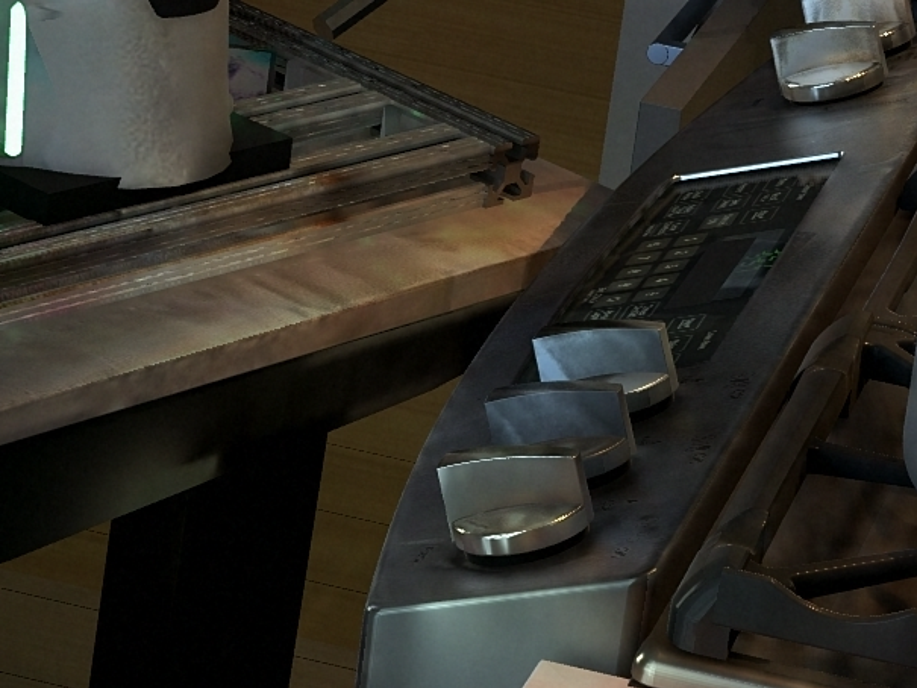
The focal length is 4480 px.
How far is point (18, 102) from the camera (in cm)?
224.5
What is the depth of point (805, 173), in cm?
204.0
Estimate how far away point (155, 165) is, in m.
2.266
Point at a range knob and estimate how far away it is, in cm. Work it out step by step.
Position in the image: (825, 46)
Opposite edges: (776, 71), (883, 50)
Size in the image = sqrt((883 - 776)^2 + (71 - 50)^2) = 109 px
True size ≈ 5.3 cm
Distance from the camera = focal length * true size / size in the image = 4480 * 5.3 / 109 = 217.8 cm
